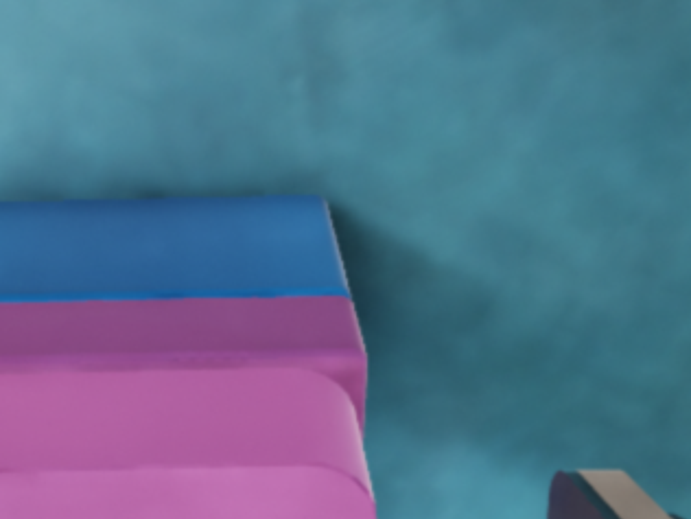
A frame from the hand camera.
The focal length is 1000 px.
Which is closer to the camera if you compare the spot at pixel (563, 266) and the purple block seen at (165, 500)?
The purple block seen at (165, 500).

Which is closer to the camera if you compare the spot at pixel (521, 469) and the blue block seen at (132, 248)?
The blue block seen at (132, 248).

Which is closer to the camera if you compare the spot at pixel (208, 290) and the spot at pixel (425, 154)?
The spot at pixel (208, 290).

Which is closer to the camera if you compare the spot at pixel (464, 213) and the spot at pixel (444, 517)?
The spot at pixel (464, 213).

